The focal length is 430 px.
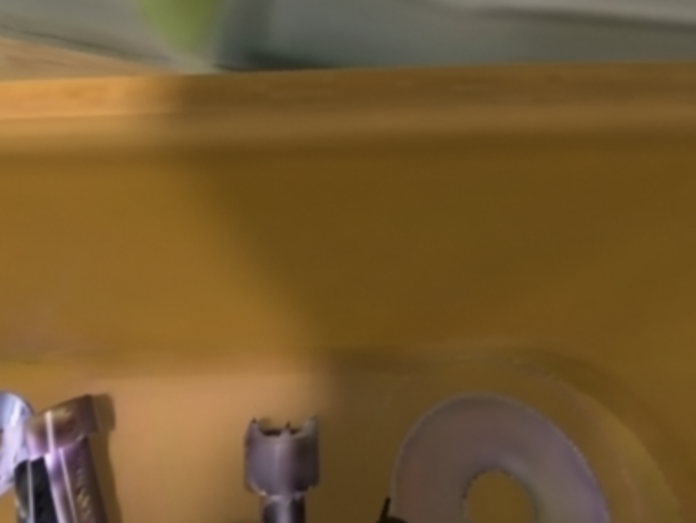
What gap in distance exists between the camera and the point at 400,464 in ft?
0.25

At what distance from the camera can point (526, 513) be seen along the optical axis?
7.7 centimetres

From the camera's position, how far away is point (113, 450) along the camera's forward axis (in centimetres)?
7.4

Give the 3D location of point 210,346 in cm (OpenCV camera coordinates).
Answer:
(-2.4, 1.3, 7.3)

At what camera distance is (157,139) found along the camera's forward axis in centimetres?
2.5

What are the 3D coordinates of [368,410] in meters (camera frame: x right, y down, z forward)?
(0.003, 0.024, 0.079)

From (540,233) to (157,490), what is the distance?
2.74 inches

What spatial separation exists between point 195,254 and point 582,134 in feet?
0.11

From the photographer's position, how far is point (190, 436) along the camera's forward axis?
0.246 feet

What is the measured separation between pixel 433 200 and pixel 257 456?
0.159ft

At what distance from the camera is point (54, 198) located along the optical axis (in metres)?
0.03

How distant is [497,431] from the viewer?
78 mm

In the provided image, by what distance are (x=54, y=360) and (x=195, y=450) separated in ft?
0.09

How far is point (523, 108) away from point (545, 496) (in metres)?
0.07

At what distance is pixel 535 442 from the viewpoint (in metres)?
0.08

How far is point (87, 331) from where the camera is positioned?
0.199 feet

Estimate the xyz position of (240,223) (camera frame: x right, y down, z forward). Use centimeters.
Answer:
(-1.0, -0.4, 3.6)
